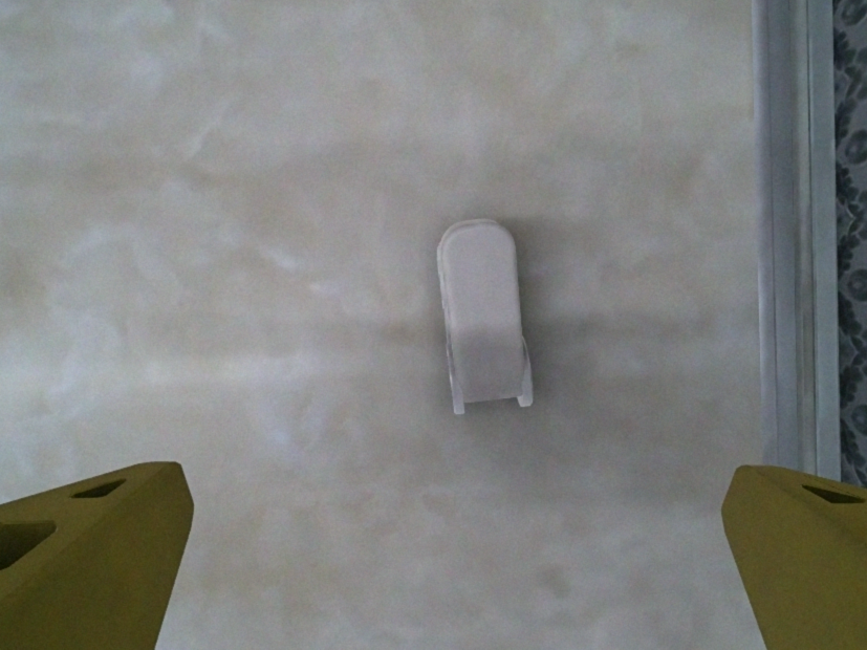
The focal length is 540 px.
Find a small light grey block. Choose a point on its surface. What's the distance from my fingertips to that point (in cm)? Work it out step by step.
Where the fingertips would meet: pixel (460, 482), depth ≈ 9.5 cm
Small light grey block: pixel (482, 290), depth ≈ 17.1 cm
Ahead = object depth - fingertip depth = 17.1 - 9.5 = 7.6 cm
Right of the fingertips ≈ 1.3 cm
Down from the fingertips ≈ -3.7 cm
Total distance = √(ahead² + right² + down²) = √(7.6² + 1.3² + (-3.7)²) = 8.6 cm
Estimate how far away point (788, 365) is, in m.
0.250
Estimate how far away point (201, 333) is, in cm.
21.4
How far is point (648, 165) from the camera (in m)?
0.204
